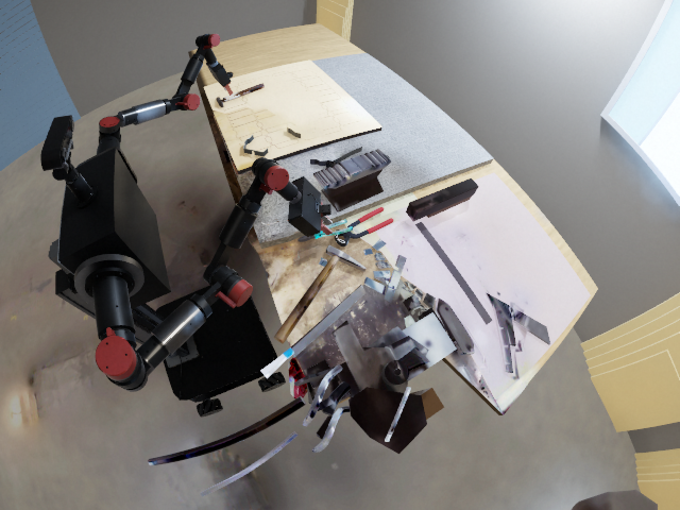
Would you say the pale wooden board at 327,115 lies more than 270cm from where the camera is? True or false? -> False
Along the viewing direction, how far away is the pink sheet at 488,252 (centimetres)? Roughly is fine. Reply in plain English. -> From the lens, the pink sheet at 488,252 is about 98cm away.
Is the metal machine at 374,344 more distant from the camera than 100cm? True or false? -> False
